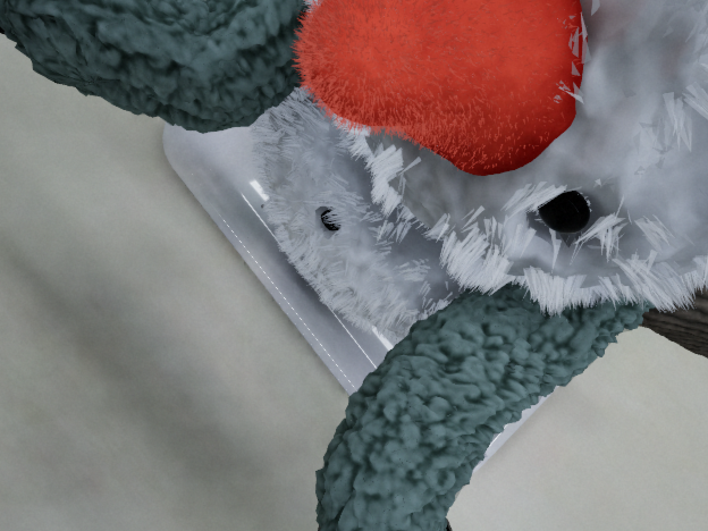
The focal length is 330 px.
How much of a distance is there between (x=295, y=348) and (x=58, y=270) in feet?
0.428

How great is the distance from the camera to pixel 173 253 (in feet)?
0.623

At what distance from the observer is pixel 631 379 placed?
0.202 metres

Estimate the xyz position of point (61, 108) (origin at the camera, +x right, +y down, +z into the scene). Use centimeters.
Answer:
(-16.5, -8.8, 20.2)

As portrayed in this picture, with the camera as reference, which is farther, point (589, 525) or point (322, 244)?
point (589, 525)

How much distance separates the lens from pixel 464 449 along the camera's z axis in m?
0.069

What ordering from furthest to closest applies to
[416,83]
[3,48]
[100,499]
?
1. [3,48]
2. [100,499]
3. [416,83]

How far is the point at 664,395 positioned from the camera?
7.96 inches

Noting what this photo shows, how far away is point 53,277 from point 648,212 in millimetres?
240

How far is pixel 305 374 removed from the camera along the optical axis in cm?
18.2

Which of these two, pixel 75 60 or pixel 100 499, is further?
pixel 100 499

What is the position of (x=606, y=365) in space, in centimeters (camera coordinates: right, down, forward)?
(16.5, 6.6, 20.2)

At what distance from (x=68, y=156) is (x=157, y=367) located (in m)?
0.128

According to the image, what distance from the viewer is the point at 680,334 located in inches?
3.67

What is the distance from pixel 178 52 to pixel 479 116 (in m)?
0.073

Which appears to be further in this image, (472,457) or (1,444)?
(1,444)

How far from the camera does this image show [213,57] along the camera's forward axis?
3.16 inches

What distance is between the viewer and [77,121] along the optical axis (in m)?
0.201

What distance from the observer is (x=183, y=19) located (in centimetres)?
7.9

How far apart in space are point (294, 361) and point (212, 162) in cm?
12.5

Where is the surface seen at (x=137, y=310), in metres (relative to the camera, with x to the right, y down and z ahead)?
(-0.115, 0.025, 0.181)

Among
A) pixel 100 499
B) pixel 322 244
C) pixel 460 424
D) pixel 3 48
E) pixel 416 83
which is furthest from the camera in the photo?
pixel 3 48

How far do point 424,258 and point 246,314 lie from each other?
122mm
